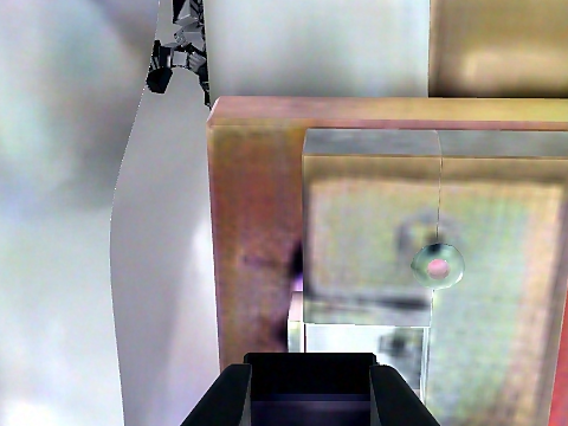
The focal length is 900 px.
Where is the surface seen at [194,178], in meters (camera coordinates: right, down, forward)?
(-0.052, -0.020, 0.526)

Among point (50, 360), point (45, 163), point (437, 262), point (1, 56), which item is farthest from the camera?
point (50, 360)

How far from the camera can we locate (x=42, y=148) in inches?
14.34

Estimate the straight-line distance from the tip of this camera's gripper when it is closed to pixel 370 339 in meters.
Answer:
0.021

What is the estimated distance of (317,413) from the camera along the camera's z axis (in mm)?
109

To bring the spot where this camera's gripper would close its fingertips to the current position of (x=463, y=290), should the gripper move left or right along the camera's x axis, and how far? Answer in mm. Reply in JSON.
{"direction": "right", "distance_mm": 21}

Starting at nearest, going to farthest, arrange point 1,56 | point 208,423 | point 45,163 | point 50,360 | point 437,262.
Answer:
point 208,423 → point 437,262 → point 1,56 → point 45,163 → point 50,360

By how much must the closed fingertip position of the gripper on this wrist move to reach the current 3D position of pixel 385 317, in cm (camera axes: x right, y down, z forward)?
(1.1, -1.0, 0.8)

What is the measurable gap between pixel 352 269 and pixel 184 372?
314 mm

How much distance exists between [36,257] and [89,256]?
2.3 centimetres

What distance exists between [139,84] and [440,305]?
0.255 m

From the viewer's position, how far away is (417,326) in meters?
0.124

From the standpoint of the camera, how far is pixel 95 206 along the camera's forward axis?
0.391 meters

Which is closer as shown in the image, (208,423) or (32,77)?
(208,423)

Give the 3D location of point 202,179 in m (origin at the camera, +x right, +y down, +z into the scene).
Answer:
(-0.047, -0.020, 0.524)

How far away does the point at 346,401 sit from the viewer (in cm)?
10.8

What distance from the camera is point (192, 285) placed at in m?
0.458

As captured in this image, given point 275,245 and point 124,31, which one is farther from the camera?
point 124,31

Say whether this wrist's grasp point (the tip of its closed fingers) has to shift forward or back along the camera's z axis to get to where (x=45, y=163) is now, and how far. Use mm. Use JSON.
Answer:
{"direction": "forward", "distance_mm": 254}

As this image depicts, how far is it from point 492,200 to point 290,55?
0.038 metres

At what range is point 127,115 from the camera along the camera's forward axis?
366mm

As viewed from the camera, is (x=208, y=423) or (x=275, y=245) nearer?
(x=208, y=423)

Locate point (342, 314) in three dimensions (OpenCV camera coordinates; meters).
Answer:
(0.008, 0.014, 0.124)

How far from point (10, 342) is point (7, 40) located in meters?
0.136

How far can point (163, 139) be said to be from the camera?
55.6 centimetres

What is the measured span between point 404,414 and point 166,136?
1.563 ft

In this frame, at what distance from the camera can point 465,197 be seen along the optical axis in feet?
0.377
